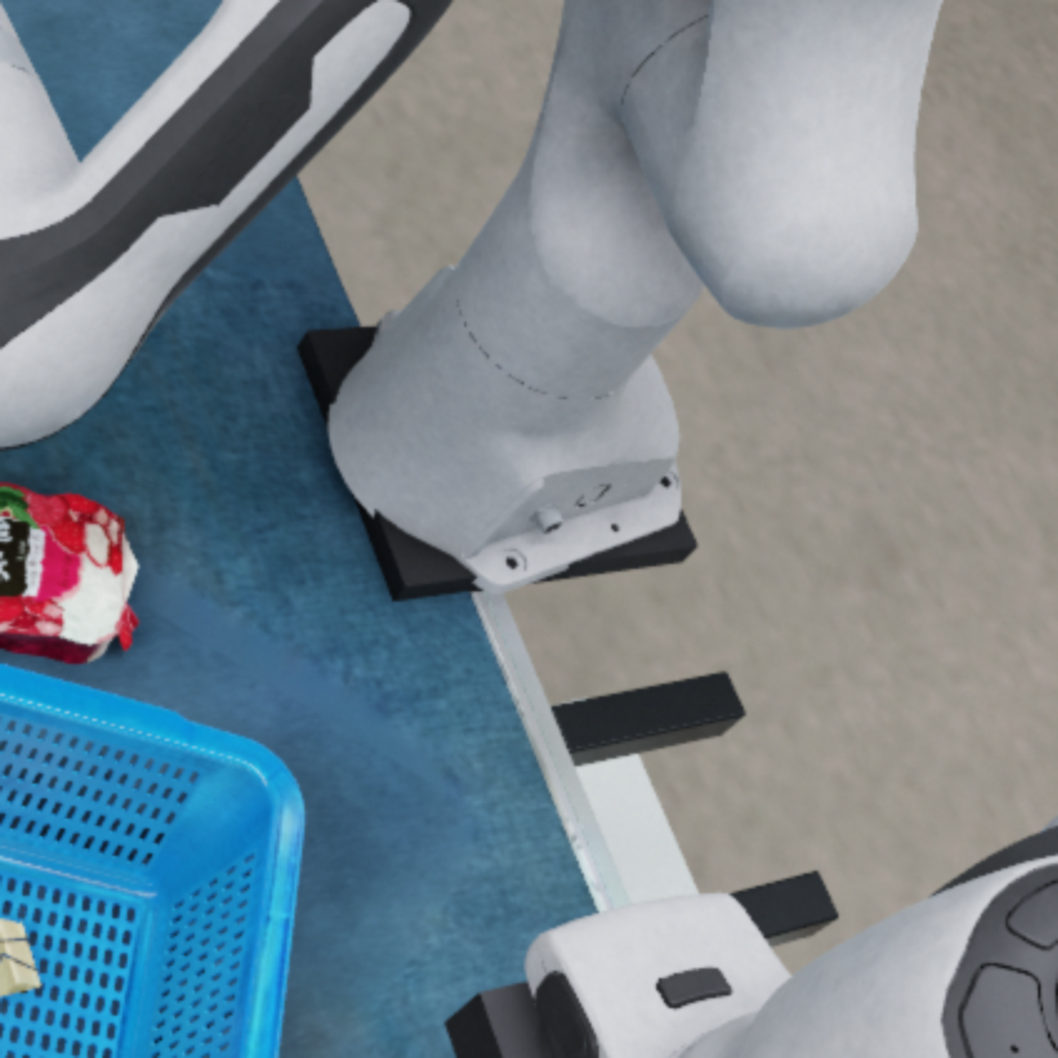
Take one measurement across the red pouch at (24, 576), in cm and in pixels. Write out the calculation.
Real span ≈ 8.6 cm
Endpoints: (12, 651), (39, 494)
Span in the image = √((39 - 12)² + (651 - 494)²) = 159 px
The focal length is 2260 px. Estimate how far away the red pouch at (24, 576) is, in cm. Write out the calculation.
Depth = focal length · real span / span in the image = 2260 · 8.6 / 159 = 122.2 cm
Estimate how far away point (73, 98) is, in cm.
135.1
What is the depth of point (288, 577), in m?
1.233
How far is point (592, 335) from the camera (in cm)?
112.6
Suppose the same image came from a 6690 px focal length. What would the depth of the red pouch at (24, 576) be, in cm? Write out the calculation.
Depth = focal length · real span / span in the image = 6690 · 8.6 / 159 = 361.8 cm
